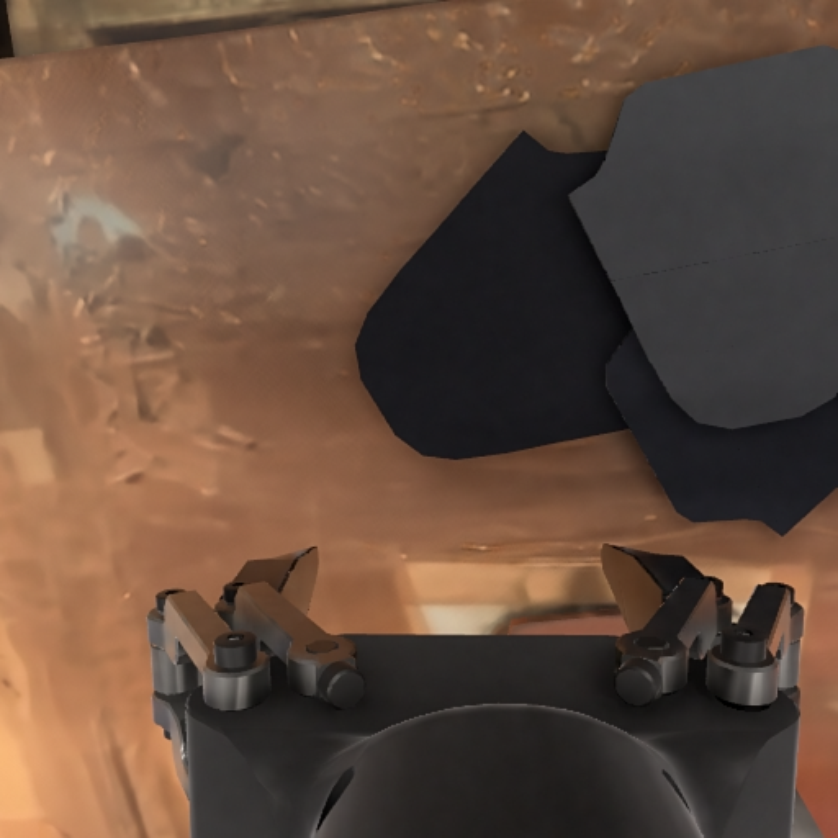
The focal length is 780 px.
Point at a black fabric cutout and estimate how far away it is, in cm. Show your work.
Pixel: (547, 305)
Endpoints: (471, 186), (509, 453)
Apparent span = sqrt((509 - 471)**2 + (453 - 186)**2) = 270 px
True span ~ 9.5 cm
Distance from the camera = focal length * true span / apparent span = 780 * 9.5 / 270 = 27.4 cm
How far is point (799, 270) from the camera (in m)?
0.263
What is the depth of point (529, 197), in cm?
26.3
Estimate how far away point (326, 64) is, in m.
0.256
